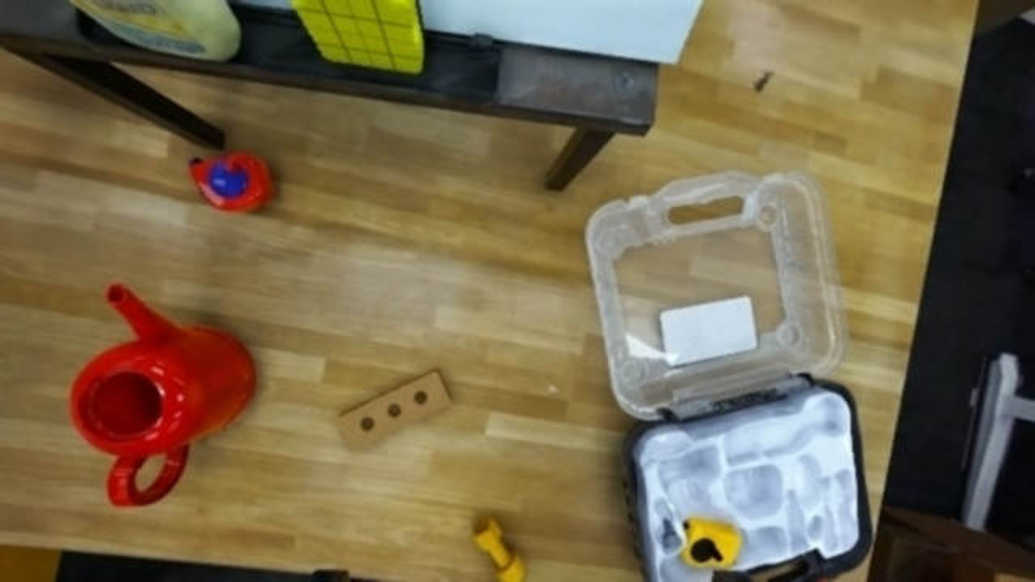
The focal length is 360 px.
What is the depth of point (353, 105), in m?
0.384
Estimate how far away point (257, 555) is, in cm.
37.8
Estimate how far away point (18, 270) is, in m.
0.347
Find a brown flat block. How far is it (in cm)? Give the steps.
Pixel: (439, 392)
Endpoints: (343, 435), (446, 383)
Apparent size = sqrt((446 - 343)^2 + (435 - 383)^2) = 115 px
True size: about 11.7 cm
Distance = focal length * true size / apparent size = 360 * 11.7 / 115 = 36.6 cm
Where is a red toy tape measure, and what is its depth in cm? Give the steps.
Pixel: (227, 185)
Endpoints: (228, 157), (233, 213)
Apparent size = sqrt((233 - 228)^2 + (213 - 157)^2) = 56 px
True size: about 5.2 cm
Distance = focal length * true size / apparent size = 360 * 5.2 / 56 = 33.4 cm
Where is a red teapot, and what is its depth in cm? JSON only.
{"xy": [177, 387], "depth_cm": 29.3}
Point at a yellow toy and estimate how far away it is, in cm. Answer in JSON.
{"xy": [709, 547], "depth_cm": 40.1}
